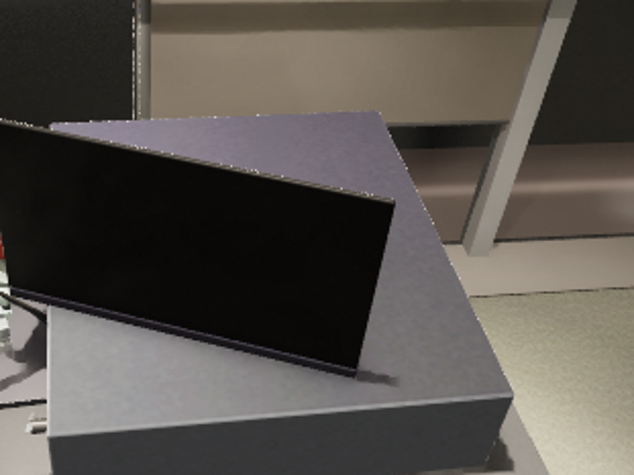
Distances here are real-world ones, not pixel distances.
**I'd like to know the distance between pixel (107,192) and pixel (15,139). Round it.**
Approximately 0.1 meters

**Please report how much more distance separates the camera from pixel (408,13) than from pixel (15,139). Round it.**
Approximately 1.3 meters

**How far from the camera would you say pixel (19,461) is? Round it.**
Approximately 0.9 meters

